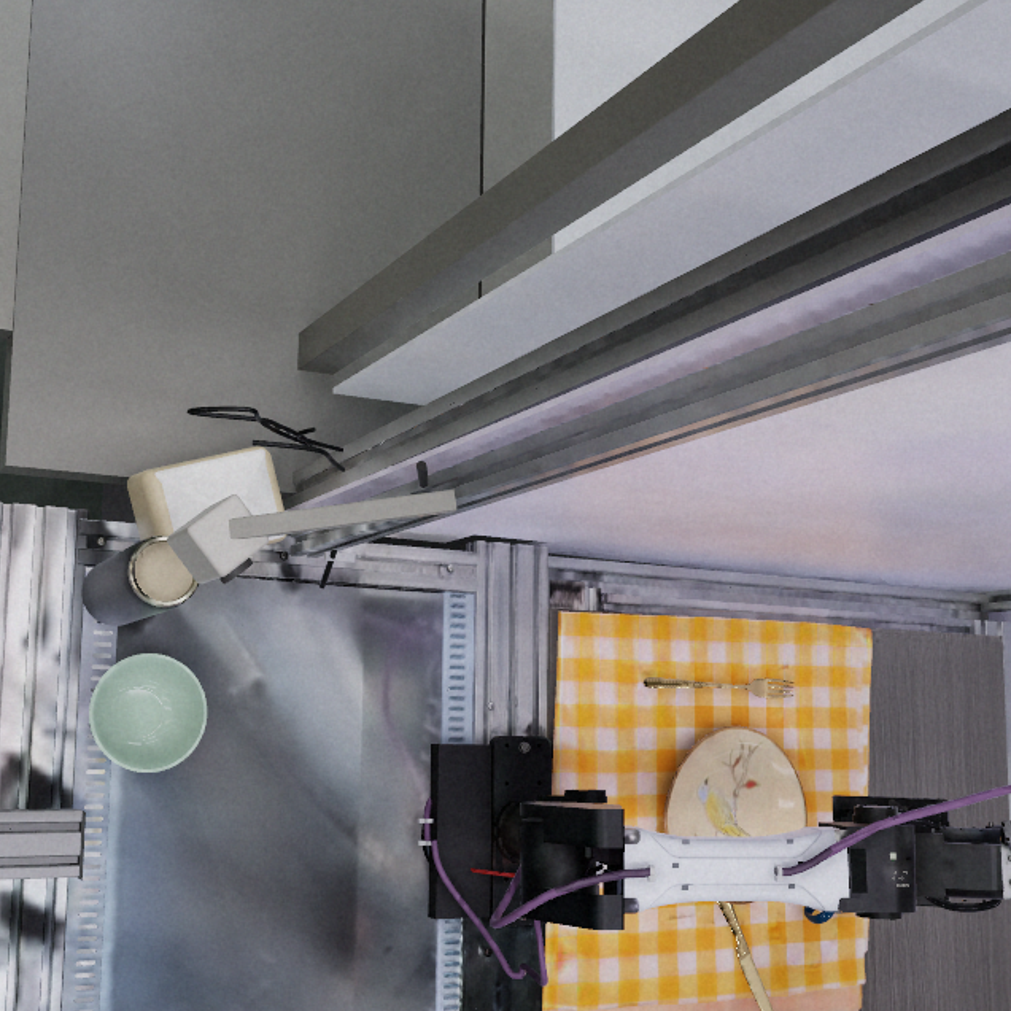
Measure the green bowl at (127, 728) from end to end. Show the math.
True size ~ 10.9 cm
Endpoints: (147, 653), (147, 772)
Apparent size = 772 - 653 = 119 px
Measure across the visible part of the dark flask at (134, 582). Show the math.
True size ~ 6.3 cm
Endpoints: (118, 553), (152, 615)
Apparent size = sqrt((152 - 118)**2 + (615 - 553)**2) = 71 px
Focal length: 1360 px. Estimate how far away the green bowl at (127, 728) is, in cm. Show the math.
Distance from the camera = focal length * true size / apparent size = 1360 * 10.9 / 119 = 124.6 cm
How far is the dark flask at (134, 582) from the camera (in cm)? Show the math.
Distance from the camera = focal length * true size / apparent size = 1360 * 6.3 / 71 = 120.7 cm
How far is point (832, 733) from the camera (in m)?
1.67
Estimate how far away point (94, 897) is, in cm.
127.3
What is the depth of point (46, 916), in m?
1.26
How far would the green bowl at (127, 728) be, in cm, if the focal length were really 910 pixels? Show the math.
Distance from the camera = focal length * true size / apparent size = 910 * 10.9 / 119 = 83.4 cm
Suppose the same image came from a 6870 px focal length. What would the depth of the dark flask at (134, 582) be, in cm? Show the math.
Distance from the camera = focal length * true size / apparent size = 6870 * 6.3 / 71 = 609.6 cm
